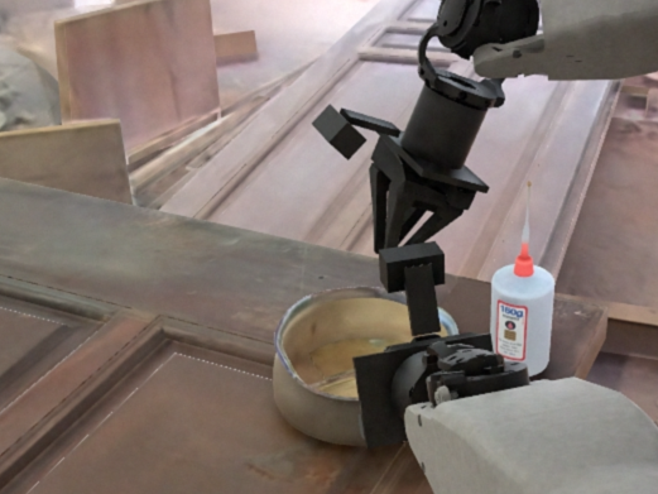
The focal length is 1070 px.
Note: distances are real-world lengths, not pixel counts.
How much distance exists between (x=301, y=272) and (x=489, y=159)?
142.7cm

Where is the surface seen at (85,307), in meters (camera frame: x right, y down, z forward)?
(-0.244, 0.061, 1.084)

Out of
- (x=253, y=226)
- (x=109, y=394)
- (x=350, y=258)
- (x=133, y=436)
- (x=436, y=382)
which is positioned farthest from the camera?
(x=253, y=226)

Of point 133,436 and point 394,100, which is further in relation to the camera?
point 394,100

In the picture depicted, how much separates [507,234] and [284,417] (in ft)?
4.313

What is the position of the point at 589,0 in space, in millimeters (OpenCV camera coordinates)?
(194, -184, 799)

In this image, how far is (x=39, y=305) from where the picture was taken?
110.8 centimetres

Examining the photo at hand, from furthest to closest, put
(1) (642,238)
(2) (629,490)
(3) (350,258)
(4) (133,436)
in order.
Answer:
(1) (642,238), (3) (350,258), (4) (133,436), (2) (629,490)

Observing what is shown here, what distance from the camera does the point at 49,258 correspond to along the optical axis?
3.824 feet

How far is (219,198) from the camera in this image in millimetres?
2364

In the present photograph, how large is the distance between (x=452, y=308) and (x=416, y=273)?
11.98 inches

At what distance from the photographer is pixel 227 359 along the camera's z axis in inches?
39.64

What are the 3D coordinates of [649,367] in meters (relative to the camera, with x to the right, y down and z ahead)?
(0.662, 0.247, 2.184)

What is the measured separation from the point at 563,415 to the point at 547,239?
1.627m

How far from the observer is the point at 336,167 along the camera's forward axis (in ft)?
8.118

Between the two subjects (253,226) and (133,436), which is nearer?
(133,436)

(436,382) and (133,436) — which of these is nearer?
(436,382)

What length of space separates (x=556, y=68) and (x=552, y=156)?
164.1 centimetres

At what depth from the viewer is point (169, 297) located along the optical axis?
108.4cm

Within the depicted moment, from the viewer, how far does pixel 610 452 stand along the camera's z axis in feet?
1.606

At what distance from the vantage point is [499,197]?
2299 mm

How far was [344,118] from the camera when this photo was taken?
84.9cm

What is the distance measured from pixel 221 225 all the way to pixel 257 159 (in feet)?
4.370
